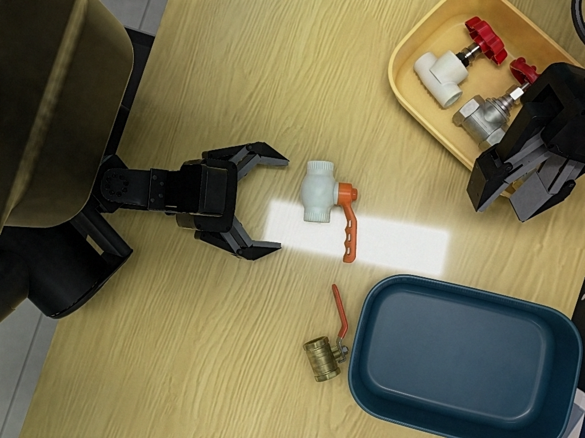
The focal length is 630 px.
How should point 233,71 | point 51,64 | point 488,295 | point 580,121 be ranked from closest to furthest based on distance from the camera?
point 51,64 < point 580,121 < point 488,295 < point 233,71

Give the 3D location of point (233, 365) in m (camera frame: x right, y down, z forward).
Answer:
(-0.073, 0.183, 0.785)

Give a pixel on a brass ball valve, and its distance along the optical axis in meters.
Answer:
(317,350), 0.745 meters

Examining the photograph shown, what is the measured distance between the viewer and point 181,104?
81.0 centimetres

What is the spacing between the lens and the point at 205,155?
697 mm

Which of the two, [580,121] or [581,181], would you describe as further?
[581,181]

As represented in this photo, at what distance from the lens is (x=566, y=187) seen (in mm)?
538

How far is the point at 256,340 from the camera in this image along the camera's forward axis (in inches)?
30.87

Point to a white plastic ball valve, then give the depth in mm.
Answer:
(323, 199), 743 mm

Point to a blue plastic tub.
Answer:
[500, 385]

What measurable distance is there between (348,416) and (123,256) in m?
0.343

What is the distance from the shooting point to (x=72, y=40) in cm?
38.4

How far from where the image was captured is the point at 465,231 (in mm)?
767

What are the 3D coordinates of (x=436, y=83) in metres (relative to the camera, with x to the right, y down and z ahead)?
(0.170, -0.160, 0.745)

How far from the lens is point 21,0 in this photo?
29.7 centimetres

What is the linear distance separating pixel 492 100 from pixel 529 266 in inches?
8.01

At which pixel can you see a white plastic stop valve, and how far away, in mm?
(430,70), 746 mm

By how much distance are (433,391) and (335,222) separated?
0.236m

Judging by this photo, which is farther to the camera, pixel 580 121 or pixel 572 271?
pixel 572 271

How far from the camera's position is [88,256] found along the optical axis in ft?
2.027

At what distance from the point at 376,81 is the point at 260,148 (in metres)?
0.181
